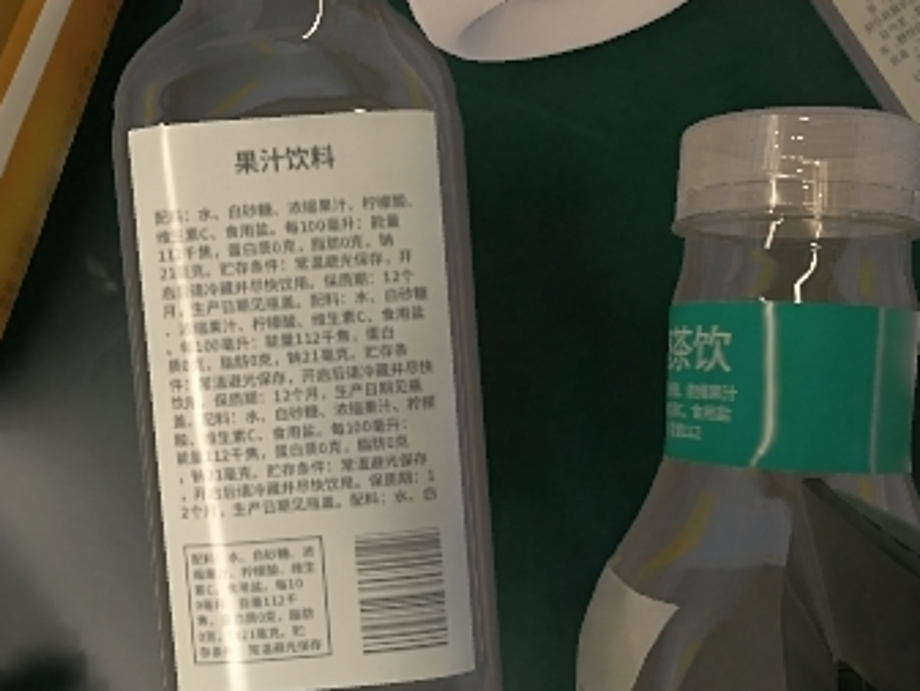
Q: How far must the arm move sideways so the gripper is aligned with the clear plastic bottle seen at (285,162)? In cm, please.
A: I'd say 1.5 cm to the left.
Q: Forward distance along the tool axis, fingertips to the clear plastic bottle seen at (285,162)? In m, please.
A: Looks like 0.084 m.
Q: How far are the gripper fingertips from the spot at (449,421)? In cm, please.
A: Around 7.6 cm, I'd say.
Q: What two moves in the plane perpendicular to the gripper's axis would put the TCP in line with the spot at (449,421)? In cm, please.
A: You'd move 0.9 cm to the right and 2.8 cm down.
